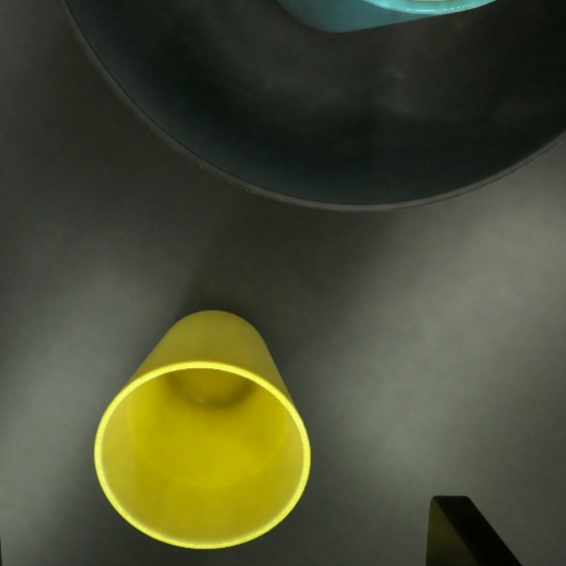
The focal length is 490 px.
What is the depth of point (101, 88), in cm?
22.1
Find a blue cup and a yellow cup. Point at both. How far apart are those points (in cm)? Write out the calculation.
Blue cup: pixel (358, 4), depth ≈ 10.6 cm
Yellow cup: pixel (187, 417), depth ≈ 24.5 cm
Difference across the image ≈ 14.2 cm
Depth difference = 24.5 - 10.6 = 13.9 cm
Total distance = sqrt(difference across the image^2 + depth difference^2) = sqrt(14.2^2 + 13.9^2) = 19.9 cm
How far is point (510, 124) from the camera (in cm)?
15.0
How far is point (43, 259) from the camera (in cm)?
24.2
